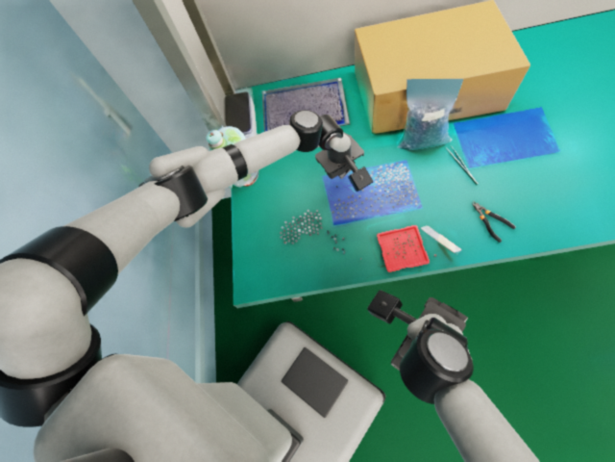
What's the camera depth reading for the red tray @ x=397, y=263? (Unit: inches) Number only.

31.8

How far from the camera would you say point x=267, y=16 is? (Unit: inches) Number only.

35.8

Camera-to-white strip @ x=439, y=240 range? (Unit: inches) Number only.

32.2

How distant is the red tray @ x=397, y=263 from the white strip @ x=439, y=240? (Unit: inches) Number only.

4.6

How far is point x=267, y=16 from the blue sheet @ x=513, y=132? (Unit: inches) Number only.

28.6

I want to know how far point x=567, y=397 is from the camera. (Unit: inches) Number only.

50.6

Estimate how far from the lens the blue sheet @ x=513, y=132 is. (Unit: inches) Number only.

35.8

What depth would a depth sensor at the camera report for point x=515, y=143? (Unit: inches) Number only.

35.2

